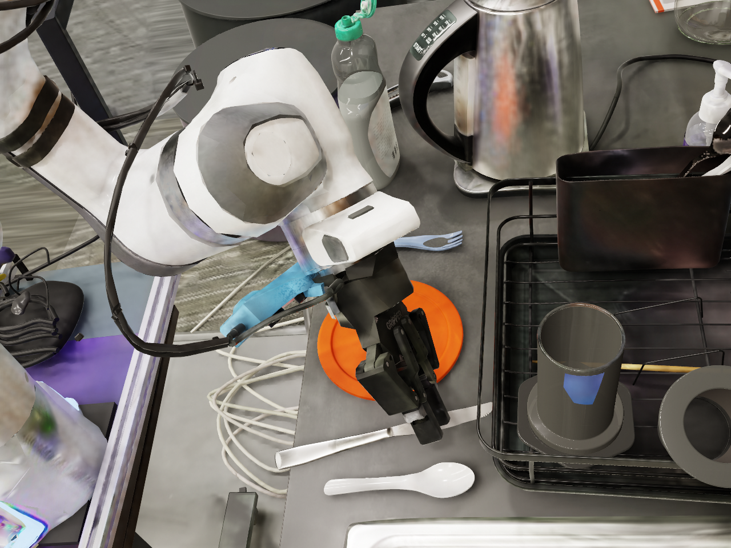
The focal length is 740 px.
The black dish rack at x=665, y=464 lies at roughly 21.2 inches from the camera.
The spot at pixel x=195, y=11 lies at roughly 90.1 inches from the camera.
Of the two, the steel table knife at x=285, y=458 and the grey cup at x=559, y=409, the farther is the steel table knife.
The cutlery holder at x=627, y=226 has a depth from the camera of 27.7 inches.
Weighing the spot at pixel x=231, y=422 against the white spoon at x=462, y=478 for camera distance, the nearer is the white spoon at x=462, y=478.
